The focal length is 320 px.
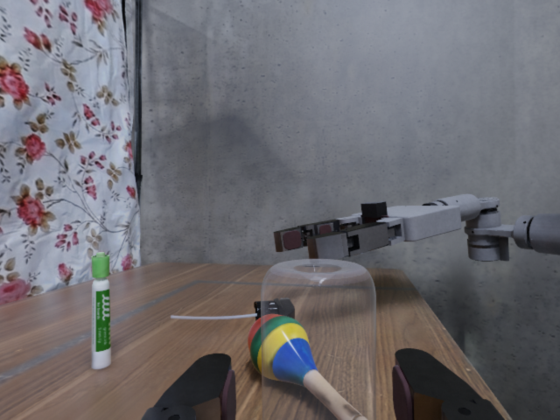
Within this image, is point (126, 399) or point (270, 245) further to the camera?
point (270, 245)

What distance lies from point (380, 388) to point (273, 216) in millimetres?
683

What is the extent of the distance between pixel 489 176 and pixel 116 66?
1.060 m

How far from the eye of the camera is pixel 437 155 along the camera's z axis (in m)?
0.845

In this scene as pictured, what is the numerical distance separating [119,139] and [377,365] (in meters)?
0.860

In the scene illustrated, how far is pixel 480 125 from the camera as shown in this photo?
2.688ft

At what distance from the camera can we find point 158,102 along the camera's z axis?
1045 mm

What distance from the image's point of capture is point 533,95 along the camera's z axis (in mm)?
790

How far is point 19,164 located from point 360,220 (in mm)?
660

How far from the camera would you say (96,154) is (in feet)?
2.728

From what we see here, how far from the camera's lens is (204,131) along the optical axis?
1.007m

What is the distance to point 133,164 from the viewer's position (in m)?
0.948

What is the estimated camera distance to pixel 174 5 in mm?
1033

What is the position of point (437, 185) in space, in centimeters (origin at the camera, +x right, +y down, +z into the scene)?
(42.6, -6.7, 84.5)

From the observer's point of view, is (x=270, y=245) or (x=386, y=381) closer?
(x=386, y=381)

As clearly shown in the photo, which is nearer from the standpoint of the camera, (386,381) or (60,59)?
(386,381)

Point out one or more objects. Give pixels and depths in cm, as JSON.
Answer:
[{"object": "clear bottle", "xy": [318, 337], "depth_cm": 14.1}, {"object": "green marker cap", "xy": [98, 265], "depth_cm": 35.0}, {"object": "black spray nozzle", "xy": [258, 316], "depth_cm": 45.0}]

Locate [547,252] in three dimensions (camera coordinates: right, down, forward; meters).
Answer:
(0.474, 0.075, 0.542)
